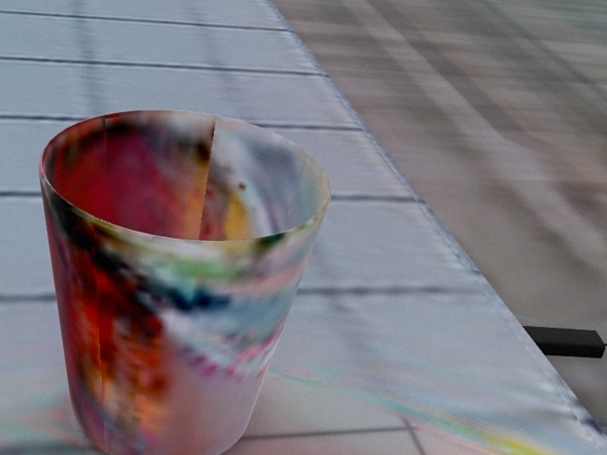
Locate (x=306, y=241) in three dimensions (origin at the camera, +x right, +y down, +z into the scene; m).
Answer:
(0.001, 0.003, 0.232)

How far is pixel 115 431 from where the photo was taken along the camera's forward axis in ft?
0.823

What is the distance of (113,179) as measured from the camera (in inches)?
10.62

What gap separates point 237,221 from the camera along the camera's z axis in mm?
280

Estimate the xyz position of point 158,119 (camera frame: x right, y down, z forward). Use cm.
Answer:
(-3.9, -2.9, 27.0)

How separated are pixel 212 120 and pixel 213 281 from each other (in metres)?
0.067

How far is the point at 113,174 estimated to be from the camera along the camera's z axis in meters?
0.269

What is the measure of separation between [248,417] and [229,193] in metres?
0.062

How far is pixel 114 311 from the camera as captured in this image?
0.227m

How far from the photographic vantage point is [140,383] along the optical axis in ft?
0.781

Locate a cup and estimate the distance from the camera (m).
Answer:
[228,200], 0.279 m

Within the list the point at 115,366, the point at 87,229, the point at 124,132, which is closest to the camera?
the point at 87,229

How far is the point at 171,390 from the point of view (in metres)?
0.239

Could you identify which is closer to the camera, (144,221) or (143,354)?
(143,354)

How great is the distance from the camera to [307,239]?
232 millimetres

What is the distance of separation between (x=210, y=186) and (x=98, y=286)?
6.3cm

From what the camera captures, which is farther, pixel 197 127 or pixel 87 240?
pixel 197 127
